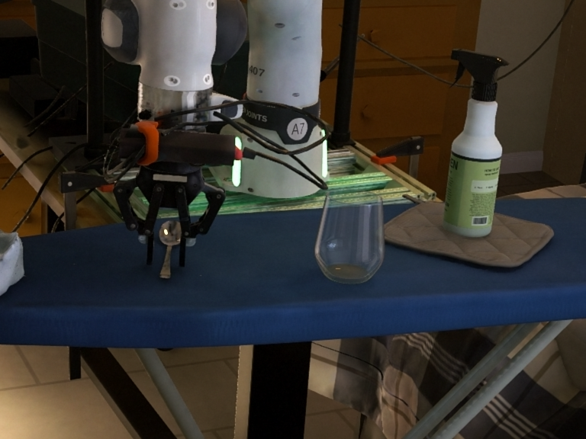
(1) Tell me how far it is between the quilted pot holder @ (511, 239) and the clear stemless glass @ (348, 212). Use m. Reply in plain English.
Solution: Measured point to point, the quilted pot holder @ (511, 239) and the clear stemless glass @ (348, 212) are 0.32 meters apart.
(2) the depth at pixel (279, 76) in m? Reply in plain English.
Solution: The camera sees pixel (279, 76) at a depth of 2.05 meters.
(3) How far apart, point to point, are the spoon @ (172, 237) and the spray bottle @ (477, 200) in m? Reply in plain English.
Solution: The spoon @ (172, 237) and the spray bottle @ (477, 200) sit about 0.42 meters from each other.
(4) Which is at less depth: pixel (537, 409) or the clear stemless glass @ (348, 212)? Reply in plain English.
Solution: In the comparison between pixel (537, 409) and the clear stemless glass @ (348, 212), the closer to the camera is the clear stemless glass @ (348, 212).
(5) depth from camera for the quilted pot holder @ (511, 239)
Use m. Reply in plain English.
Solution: From the lens, the quilted pot holder @ (511, 239) is about 1.88 meters away.
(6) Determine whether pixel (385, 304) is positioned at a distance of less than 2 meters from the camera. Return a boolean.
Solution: true
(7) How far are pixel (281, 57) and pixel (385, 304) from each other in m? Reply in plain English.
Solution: The Euclidean distance from pixel (281, 57) to pixel (385, 304) measures 0.53 meters.
